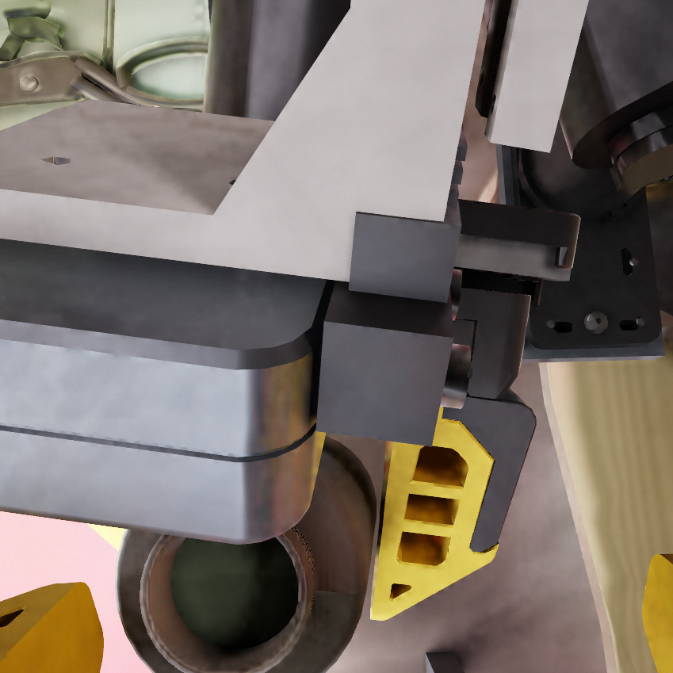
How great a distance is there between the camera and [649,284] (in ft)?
1.102

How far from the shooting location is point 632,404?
675 mm

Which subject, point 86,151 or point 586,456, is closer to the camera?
point 86,151

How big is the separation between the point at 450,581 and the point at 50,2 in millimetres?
404

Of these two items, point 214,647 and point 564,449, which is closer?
point 214,647

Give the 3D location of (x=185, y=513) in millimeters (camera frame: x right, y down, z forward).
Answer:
(-15, 17, 62)

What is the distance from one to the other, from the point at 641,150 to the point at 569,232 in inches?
5.64

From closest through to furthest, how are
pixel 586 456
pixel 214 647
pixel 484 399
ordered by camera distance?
1. pixel 214 647
2. pixel 484 399
3. pixel 586 456

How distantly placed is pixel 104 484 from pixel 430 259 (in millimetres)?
38

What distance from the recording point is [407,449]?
0.126 metres

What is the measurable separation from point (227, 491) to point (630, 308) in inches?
12.63

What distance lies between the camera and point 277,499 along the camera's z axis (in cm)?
6.2

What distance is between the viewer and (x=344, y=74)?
51 millimetres

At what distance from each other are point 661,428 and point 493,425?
63.9 centimetres

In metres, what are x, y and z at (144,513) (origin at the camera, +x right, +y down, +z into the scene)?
(-0.019, 0.018, 0.063)

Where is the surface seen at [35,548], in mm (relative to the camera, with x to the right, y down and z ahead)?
(-150, 106, 318)

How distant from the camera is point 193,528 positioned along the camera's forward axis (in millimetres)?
63

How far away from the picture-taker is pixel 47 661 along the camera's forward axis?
8.0cm

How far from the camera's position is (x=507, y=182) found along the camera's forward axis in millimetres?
360

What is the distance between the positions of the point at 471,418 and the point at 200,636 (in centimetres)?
6.1

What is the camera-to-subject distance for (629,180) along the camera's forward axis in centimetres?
25.0

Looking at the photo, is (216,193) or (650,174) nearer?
(216,193)

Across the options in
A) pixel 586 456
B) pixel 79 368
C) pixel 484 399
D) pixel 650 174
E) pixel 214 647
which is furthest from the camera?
pixel 586 456
